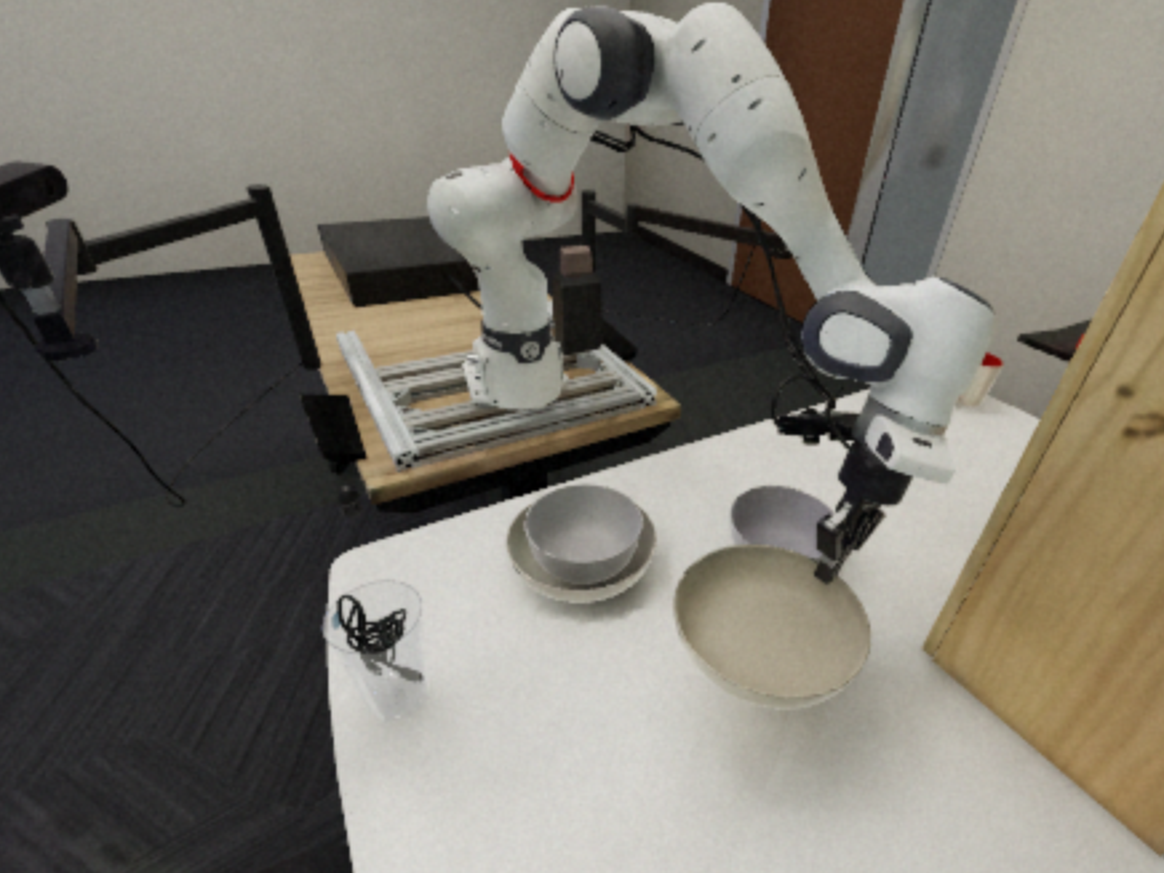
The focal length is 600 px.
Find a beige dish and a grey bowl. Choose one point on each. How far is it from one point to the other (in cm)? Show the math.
Beige dish: at (775, 658), depth ≈ 66.3 cm
Grey bowl: at (572, 548), depth ≈ 91.1 cm
Gap across the image ≈ 28.0 cm
Depth gap = 91.1 - 66.3 = 24.8 cm
Total distance = sqrt(gap across the image^2 + depth gap^2) = sqrt(28.0^2 + 24.8^2) = 37.4 cm
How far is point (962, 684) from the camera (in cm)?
77.6
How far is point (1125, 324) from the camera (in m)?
0.52
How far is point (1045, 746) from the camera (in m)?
0.70
